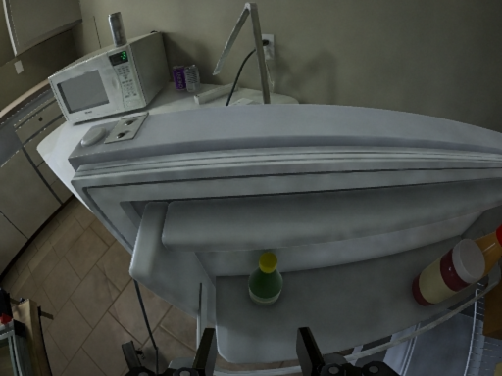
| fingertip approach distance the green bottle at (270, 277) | 4.1 inches |
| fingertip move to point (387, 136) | right 3.9 inches / up 5.2 inches / forward 1.0 inches |
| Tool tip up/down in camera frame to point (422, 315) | down |
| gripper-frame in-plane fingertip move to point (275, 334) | right 1.1 inches / down 4.3 inches |
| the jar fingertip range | 11.1 inches |
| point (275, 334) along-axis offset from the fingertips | 5.3 inches |
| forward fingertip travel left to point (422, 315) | 4.7 inches |
